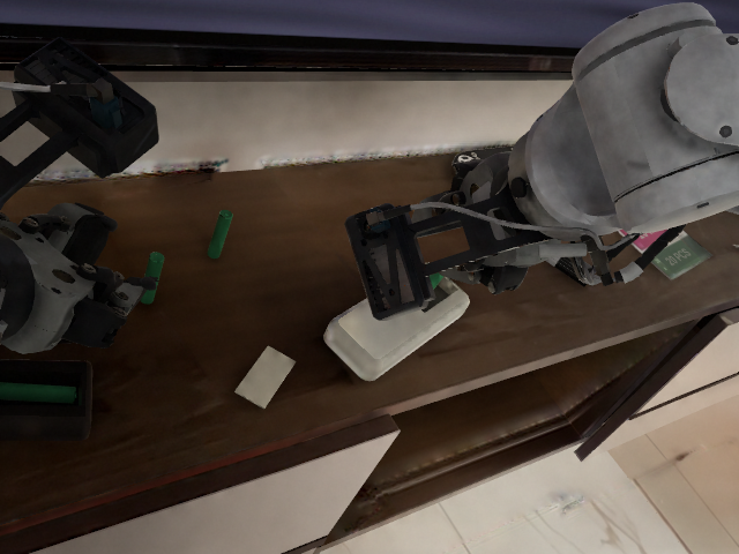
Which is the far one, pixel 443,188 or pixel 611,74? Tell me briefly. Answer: Pixel 443,188.
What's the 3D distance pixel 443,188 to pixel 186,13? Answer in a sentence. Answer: The distance is about 389 millimetres.
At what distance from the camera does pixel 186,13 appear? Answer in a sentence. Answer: I'd estimate 474 millimetres.
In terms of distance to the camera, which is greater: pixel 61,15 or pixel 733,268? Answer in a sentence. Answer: That's pixel 733,268.
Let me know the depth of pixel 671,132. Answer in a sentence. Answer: Its depth is about 373 millimetres.
